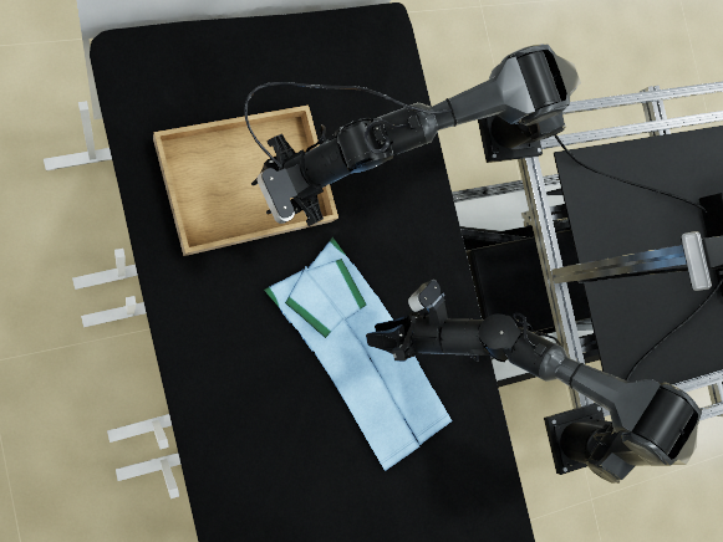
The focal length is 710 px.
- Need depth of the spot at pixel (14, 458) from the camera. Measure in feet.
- 5.7 ft
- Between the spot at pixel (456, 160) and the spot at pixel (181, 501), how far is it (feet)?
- 4.2 ft
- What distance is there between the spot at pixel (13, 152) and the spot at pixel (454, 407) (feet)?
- 4.3 ft
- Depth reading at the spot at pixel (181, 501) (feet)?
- 6.0 ft
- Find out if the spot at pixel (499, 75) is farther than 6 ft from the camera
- no
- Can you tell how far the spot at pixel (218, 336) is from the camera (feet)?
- 4.0 ft
